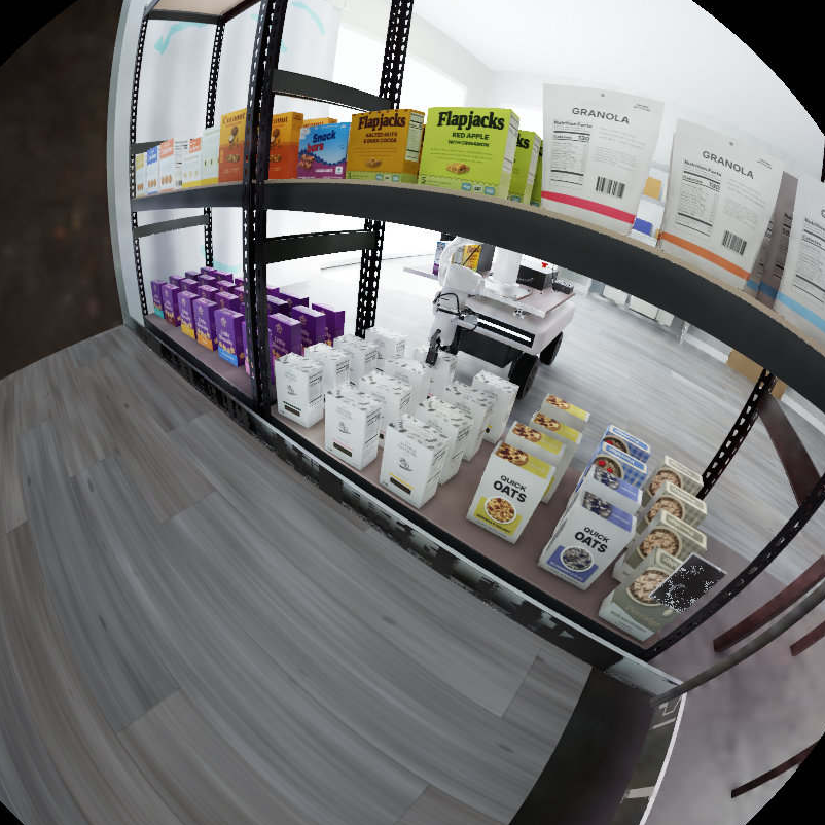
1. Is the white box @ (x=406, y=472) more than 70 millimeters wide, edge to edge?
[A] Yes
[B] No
[A] Yes
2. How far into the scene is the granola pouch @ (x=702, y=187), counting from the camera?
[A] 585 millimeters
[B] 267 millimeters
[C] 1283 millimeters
[B] 267 millimeters
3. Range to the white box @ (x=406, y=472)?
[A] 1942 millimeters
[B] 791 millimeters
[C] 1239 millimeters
[B] 791 millimeters
